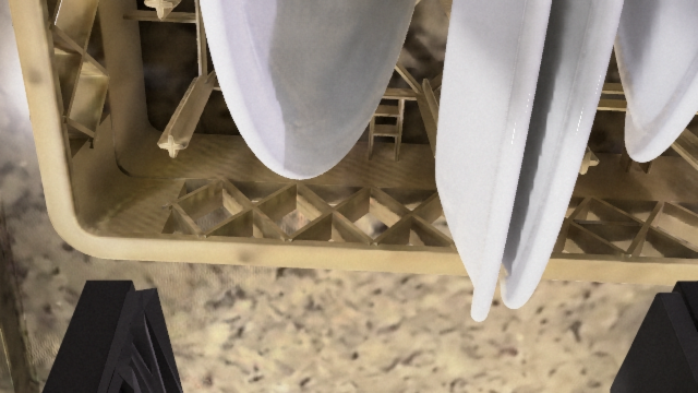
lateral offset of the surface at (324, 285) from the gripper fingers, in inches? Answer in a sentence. The lateral move that lines the hand up with the surface at (324, 285) is 0.9 inches to the left.
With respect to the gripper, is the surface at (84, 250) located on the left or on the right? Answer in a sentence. Aligning the TCP with the surface at (84, 250) requires a shift to the left.
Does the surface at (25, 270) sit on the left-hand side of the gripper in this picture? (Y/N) Y
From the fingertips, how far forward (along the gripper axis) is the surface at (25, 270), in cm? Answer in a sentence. In the gripper's forward direction, the gap from the tips to the surface at (25, 270) measures 21.7 centimeters.
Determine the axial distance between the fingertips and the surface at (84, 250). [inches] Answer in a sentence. Measured along the approach axis, the fingertips are short of the surface at (84, 250) by 5.3 inches.
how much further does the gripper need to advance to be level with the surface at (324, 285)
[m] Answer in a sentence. For the fingertips to be even with the surface at (324, 285), the arm must advance 0.213 meters.
